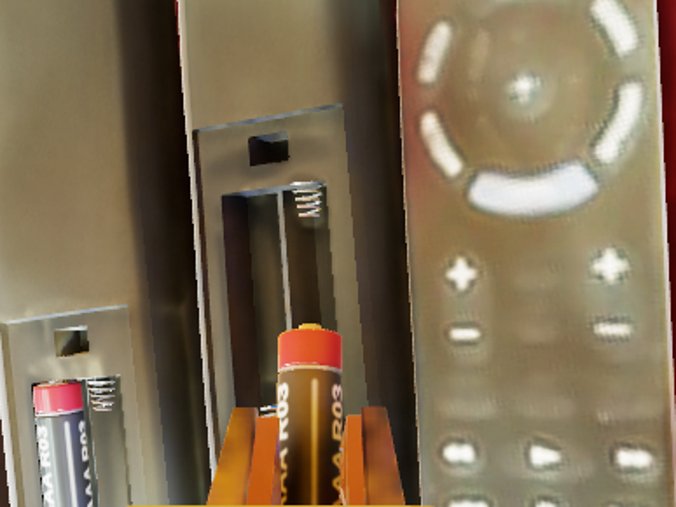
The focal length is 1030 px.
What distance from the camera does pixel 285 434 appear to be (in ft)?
0.490

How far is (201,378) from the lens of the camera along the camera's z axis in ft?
0.687

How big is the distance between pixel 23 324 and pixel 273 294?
56mm

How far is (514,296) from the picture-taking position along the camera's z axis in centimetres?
17.2

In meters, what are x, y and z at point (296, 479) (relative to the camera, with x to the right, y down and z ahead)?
(-0.006, 0.032, 0.146)

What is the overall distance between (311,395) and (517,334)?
4.1cm

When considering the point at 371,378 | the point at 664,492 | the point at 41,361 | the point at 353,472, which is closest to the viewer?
the point at 353,472

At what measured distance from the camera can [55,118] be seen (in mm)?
210

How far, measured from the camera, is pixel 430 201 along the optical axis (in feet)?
0.585

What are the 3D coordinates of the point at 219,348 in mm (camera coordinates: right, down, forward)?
(-23, 18, 195)

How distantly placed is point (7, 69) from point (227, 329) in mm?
75

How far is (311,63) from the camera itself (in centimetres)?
18.4

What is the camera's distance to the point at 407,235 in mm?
181

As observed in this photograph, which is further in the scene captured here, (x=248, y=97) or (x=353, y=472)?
(x=248, y=97)

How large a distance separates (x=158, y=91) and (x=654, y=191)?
0.328ft

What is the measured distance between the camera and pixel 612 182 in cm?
16.4

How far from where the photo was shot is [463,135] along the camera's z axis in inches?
6.92

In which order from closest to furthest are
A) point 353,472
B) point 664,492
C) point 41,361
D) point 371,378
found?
point 353,472 → point 664,492 → point 371,378 → point 41,361

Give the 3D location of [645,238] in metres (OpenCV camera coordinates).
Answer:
(0.048, -0.002, 0.162)

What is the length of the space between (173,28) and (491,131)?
77mm

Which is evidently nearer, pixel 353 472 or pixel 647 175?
pixel 353 472

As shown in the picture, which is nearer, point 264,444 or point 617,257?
point 264,444

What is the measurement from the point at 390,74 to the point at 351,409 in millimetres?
61
